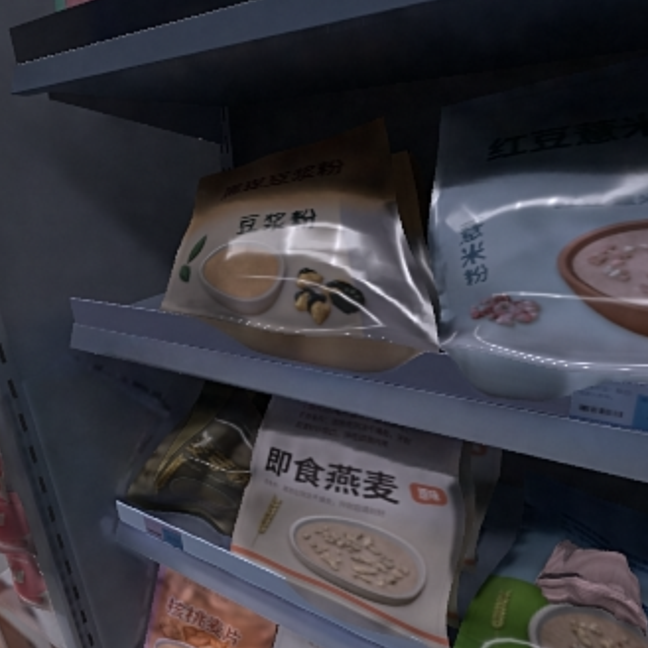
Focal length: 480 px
Quick check: how far is the dark olive bag located at 219,477 from the pink cloth located at 603,570?
Roughly 444 millimeters
Please report the distance between the lens and the pink cloth located at 603,570.
Roughly 499 millimeters
What distance separates the dark olive bag located at 219,477 from the camera?
Roughly 615 millimeters
How far do you reckon the pale blue powder bag located at 639,251 is from the spot at pixel 18,475?
Roughly 758 millimeters
From where this photo was taken, how far away is the soy milk powder bag located at 302,221?
Roughly 475 millimeters
At what distance from the camera does the pale blue powder bag located at 639,251 appear?
Roughly 342 millimeters
